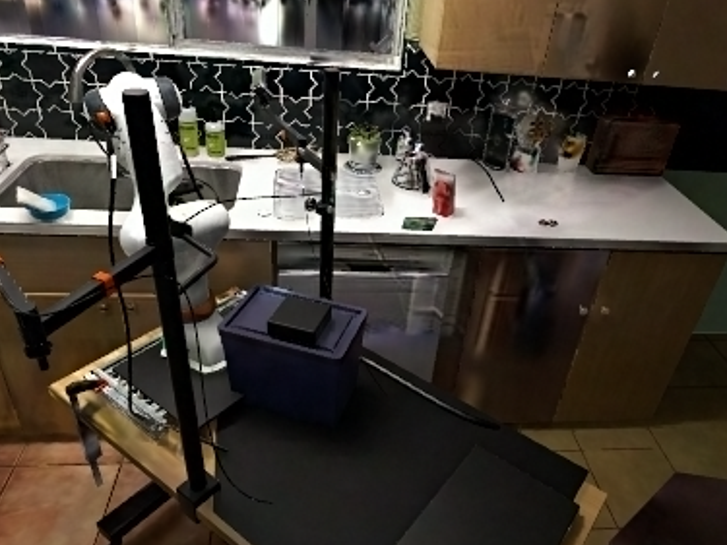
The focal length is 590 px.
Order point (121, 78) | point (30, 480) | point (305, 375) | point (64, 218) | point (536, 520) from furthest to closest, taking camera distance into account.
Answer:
1. point (30, 480)
2. point (64, 218)
3. point (121, 78)
4. point (305, 375)
5. point (536, 520)

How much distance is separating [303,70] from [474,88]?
65.1 centimetres

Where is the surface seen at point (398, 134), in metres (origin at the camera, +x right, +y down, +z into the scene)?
(0.144, -0.546, 2.354)

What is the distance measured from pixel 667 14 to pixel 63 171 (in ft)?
6.983

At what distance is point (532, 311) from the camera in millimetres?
2080

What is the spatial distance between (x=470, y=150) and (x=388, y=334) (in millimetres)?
868

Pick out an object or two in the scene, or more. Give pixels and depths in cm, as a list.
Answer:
- bread box (632, 140): 233.3 cm
- laptop (512, 528): 118.6 cm
- cupboard door (627, 340): 218.8 cm

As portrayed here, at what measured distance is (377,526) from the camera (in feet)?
3.957

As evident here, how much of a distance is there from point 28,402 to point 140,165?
1.648m

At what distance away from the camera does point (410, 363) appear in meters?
2.151

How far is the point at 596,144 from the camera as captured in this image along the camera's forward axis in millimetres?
2374

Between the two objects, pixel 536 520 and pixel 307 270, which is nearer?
pixel 536 520

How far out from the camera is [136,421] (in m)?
1.396

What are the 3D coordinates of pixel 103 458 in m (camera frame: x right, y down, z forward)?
(-0.932, 0.674, 2.194)

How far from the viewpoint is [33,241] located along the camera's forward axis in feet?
5.893

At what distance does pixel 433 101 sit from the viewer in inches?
89.96

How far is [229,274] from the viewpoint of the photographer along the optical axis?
190.7 cm

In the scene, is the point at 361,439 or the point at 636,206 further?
the point at 636,206
